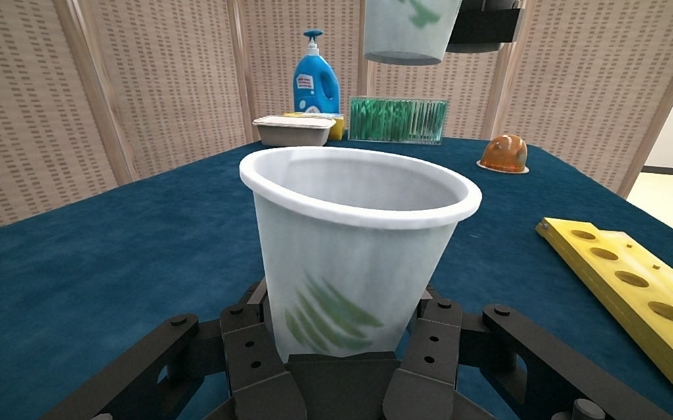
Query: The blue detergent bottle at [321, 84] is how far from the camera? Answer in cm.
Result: around 79.1 cm
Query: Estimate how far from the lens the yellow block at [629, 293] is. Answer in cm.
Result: around 18.5 cm
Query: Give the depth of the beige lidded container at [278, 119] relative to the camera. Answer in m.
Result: around 0.662 m
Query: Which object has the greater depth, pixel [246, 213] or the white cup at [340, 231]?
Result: pixel [246, 213]
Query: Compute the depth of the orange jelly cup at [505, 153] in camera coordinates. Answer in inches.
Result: around 19.4 in
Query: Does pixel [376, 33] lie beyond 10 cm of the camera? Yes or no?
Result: yes
